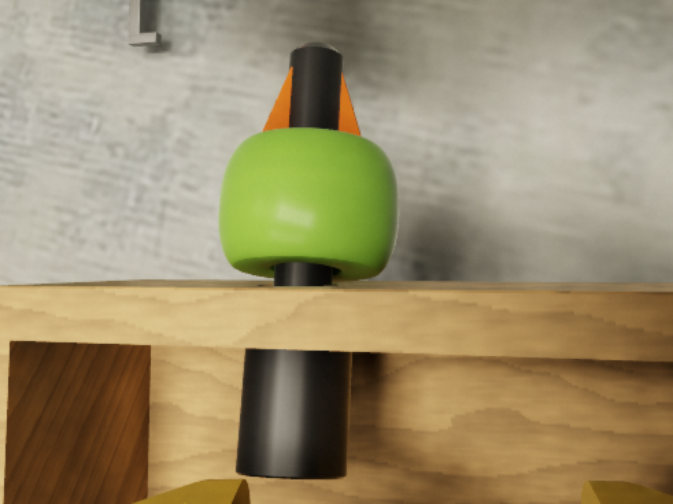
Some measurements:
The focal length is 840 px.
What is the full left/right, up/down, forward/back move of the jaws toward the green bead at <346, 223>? Left by 1.0cm, up by 1.5cm, forward by 3.9cm
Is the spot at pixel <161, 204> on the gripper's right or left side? Left
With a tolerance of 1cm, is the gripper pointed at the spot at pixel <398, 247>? No
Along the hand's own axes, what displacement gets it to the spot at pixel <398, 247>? Left by 0.2cm, down by 2.8cm, forward by 11.2cm
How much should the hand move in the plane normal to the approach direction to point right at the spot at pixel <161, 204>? Left by 6.5cm, down by 2.7cm
